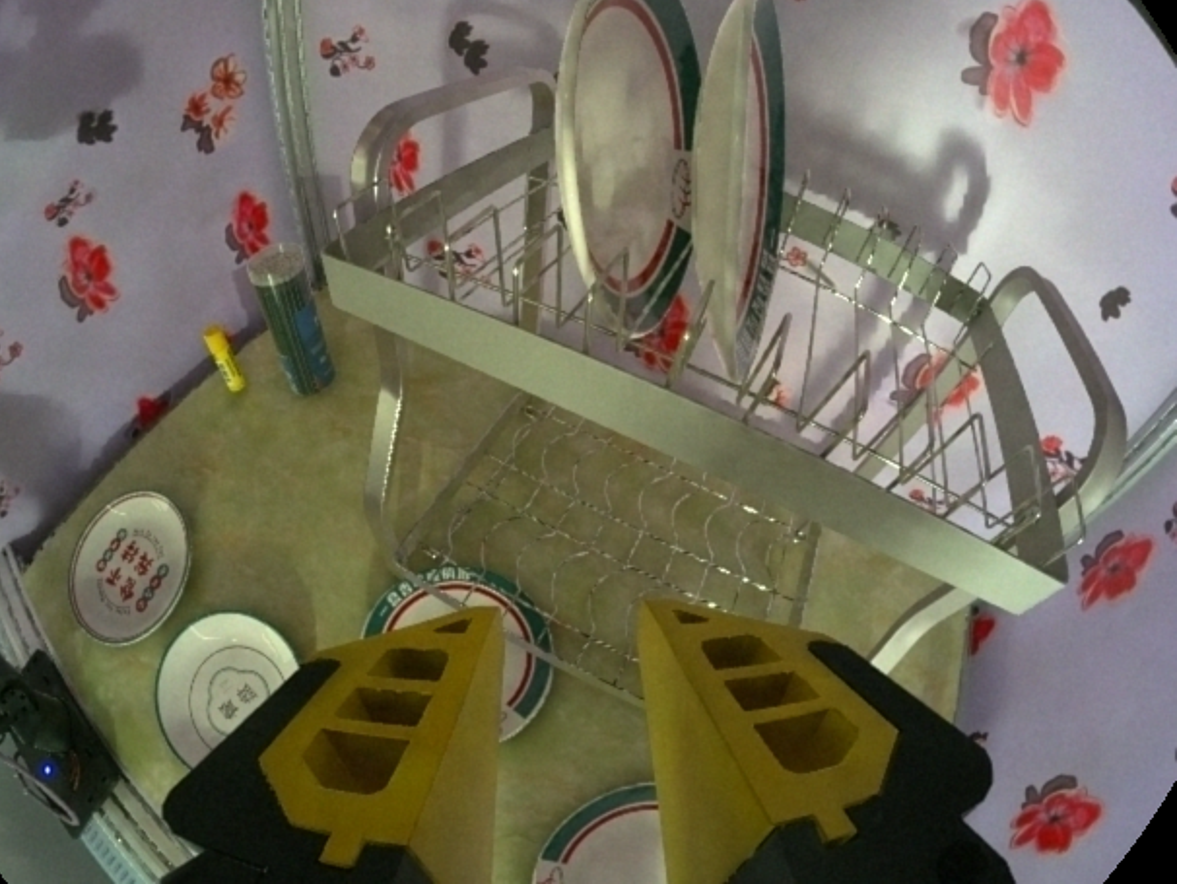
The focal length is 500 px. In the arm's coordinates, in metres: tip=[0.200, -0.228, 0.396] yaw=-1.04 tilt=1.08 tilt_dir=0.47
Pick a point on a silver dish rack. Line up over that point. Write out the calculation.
Silver dish rack: pixel (562, 381)
Going straight down, the gripper lands at: (522, 733)
Error right in the picture ≈ 0.004 m
Error up in the picture ≈ 0.097 m
Picture right, in the arm's axes = (cos(yaw), sin(yaw)) = (cos(-1.04), sin(-1.04)) = (0.506, -0.862)
Picture up, in the arm's axes = (-sin(yaw), cos(yaw)) = (0.862, 0.506)
Move = error right × picture right + error up × picture up = 0.004 × (0.506, -0.862) + 0.097 × (0.862, 0.506) = (0.086, 0.046) m
Goal = tip + move = (0.200, -0.228) + (0.086, 0.046) = (0.286, -0.182) m
Distance to move = √(0.086² + 0.046²) = 0.098 m
Lined up before the move (within 0.02 m)? 0.098 ≥ 0.02, so no
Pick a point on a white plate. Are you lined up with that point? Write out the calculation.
White plate: pixel (748, 173)
Going straight down, the gripper lands at: (522, 733)
Error right in the picture ≈ 0.117 m
Error up in the picture ≈ 0.242 m
Picture right, in the arm's axes = (cos(yaw), sin(yaw)) = (cos(-1.04), sin(-1.04)) = (0.506, -0.862)
Picture up, in the arm's axes = (-sin(yaw), cos(yaw)) = (0.862, 0.506)
Move = error right × picture right + error up × picture up = 0.117 × (0.506, -0.862) + 0.242 × (0.862, 0.506) = (0.268, 0.022) m
Goal = tip + move = (0.200, -0.228) + (0.268, 0.022) = (0.468, -0.206) m
Distance to move = √(0.268² + 0.022²) = 0.269 m
Lined up (within 0.02 m)? 0.269 ≥ 0.02, so no
